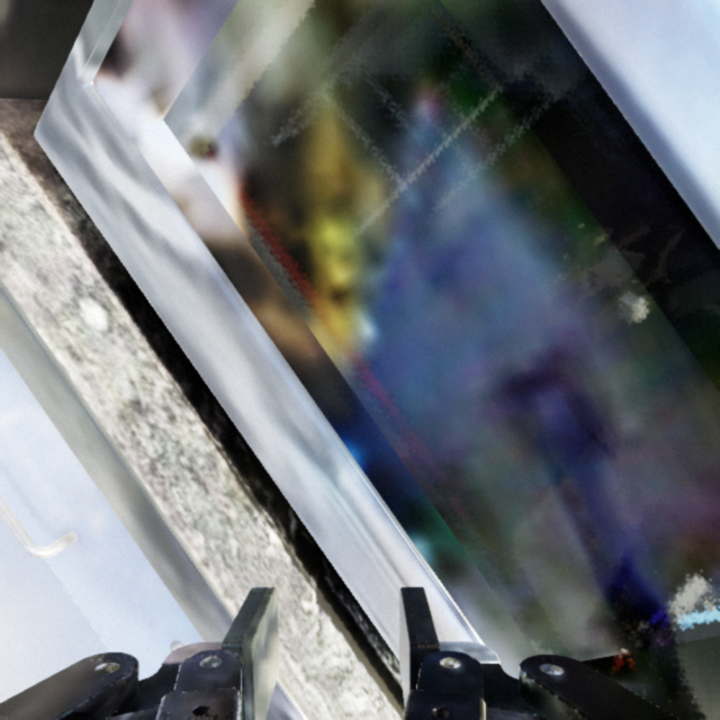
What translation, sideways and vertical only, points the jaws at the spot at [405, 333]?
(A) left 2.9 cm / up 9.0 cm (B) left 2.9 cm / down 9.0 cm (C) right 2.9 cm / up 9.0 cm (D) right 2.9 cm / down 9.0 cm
C

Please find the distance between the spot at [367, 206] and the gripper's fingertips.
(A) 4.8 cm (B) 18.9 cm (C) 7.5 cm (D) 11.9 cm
B

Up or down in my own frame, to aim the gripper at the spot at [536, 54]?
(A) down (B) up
B

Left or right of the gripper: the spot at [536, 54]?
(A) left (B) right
B

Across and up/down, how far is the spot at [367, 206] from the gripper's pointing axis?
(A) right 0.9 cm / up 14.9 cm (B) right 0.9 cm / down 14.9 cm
A

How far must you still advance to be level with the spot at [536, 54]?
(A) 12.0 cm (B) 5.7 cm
B

